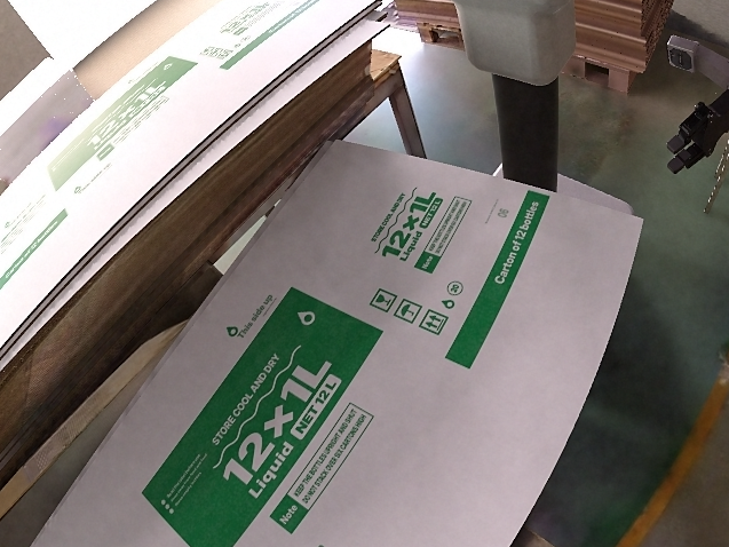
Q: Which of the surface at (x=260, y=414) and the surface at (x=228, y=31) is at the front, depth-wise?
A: the surface at (x=260, y=414)
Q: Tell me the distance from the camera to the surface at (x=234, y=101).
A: ~666 mm
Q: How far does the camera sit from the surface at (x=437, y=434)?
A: ~511 mm
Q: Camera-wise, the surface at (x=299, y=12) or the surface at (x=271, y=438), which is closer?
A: the surface at (x=271, y=438)
